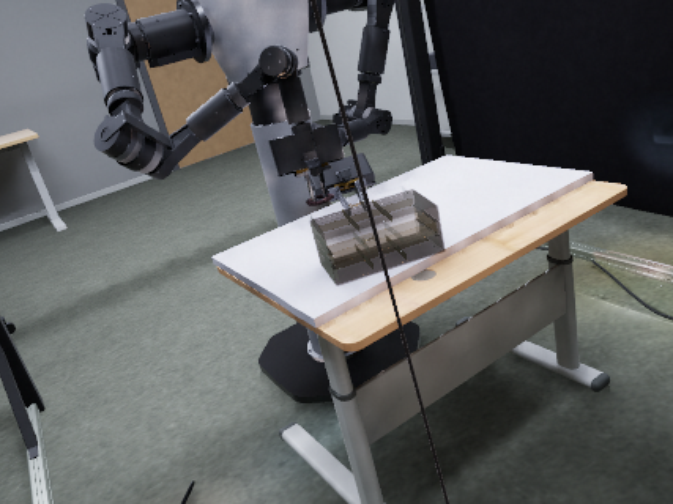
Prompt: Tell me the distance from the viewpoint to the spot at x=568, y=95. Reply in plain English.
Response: Looks like 228 cm.

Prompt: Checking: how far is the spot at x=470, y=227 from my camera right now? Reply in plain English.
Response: Somewhere near 128 cm.

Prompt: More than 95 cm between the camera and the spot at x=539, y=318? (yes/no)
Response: yes

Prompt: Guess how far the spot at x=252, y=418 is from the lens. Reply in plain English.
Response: It's 181 cm away.

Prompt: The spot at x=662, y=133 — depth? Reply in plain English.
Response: 203 cm, roughly.

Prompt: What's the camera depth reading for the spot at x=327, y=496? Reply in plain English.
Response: It's roughly 146 cm from the lens.

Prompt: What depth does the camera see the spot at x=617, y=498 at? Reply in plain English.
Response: Looks like 128 cm.

